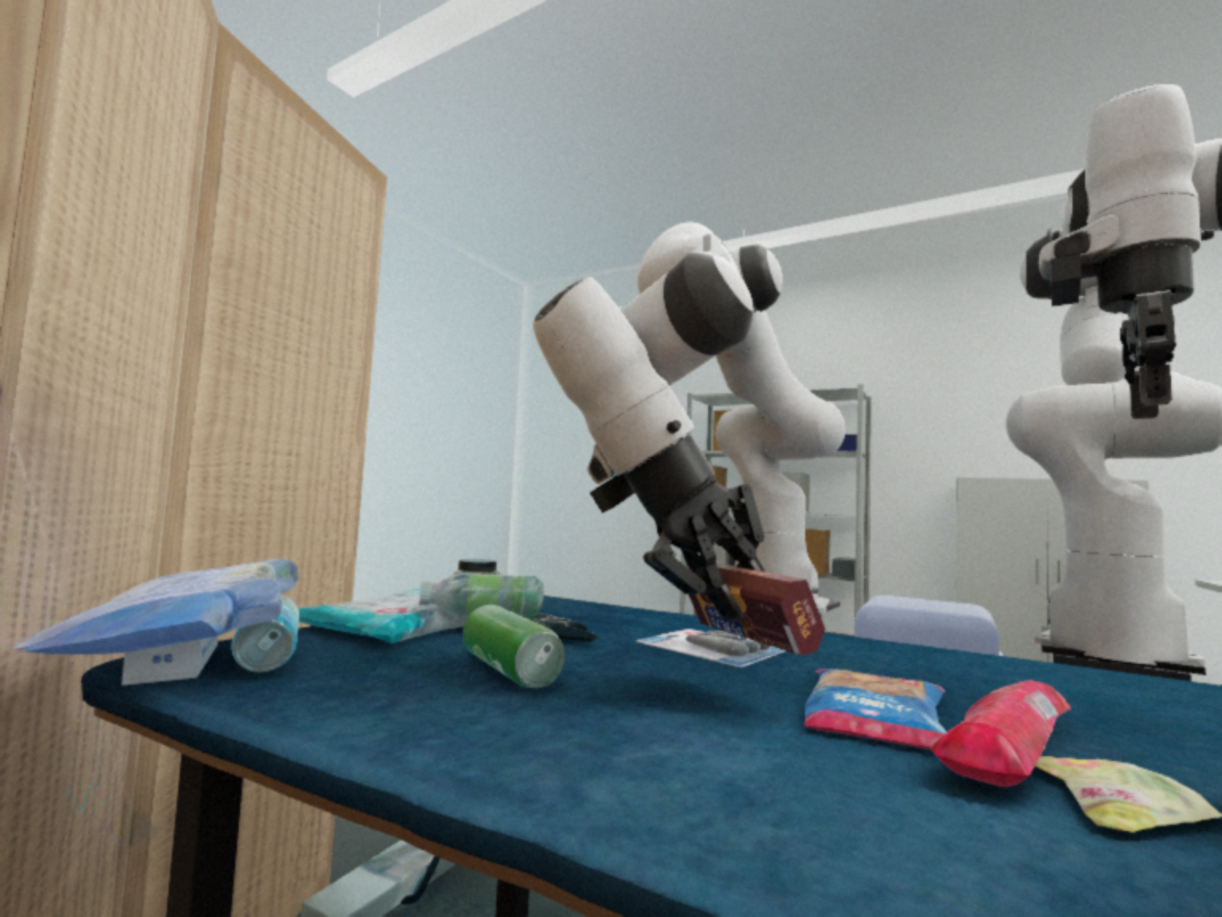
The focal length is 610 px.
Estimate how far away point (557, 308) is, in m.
0.55
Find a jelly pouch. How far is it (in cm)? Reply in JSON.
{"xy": [1138, 798], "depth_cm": 37.6}
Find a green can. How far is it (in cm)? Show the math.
Location: (495, 631)
Endpoints: (500, 671), (527, 619)
Apparent span = √((527 − 500)² + (671 − 619)²) = 59 px
Real span ≈ 5.4 cm
Distance = focal length × real span / apparent span = 610 × 5.4 / 59 = 55.8 cm
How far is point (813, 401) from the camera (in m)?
1.10
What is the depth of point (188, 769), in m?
0.58
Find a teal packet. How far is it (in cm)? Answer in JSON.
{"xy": [395, 615], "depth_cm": 75.1}
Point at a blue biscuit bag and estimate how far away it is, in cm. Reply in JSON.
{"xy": [837, 691], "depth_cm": 56.6}
